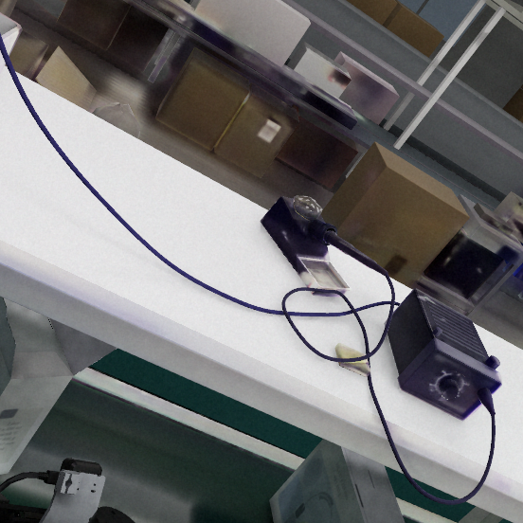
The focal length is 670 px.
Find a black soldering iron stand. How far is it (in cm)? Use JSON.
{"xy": [293, 238], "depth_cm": 94.6}
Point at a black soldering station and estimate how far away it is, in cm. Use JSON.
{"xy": [451, 367], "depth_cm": 83.0}
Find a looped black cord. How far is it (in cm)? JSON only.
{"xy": [296, 330], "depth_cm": 79.4}
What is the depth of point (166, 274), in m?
0.75
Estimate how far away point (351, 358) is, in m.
0.80
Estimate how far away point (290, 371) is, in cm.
74.3
